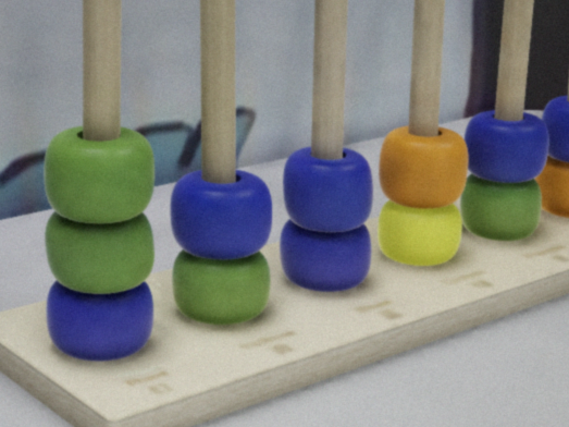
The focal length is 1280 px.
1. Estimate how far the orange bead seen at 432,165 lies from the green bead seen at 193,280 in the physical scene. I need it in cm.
Around 9.0 centimetres.
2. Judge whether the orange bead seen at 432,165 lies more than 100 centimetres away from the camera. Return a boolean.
False
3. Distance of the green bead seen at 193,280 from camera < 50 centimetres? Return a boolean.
True
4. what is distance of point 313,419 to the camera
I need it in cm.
33.1 centimetres or so.
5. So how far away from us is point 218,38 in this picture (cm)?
34.1 centimetres or so.
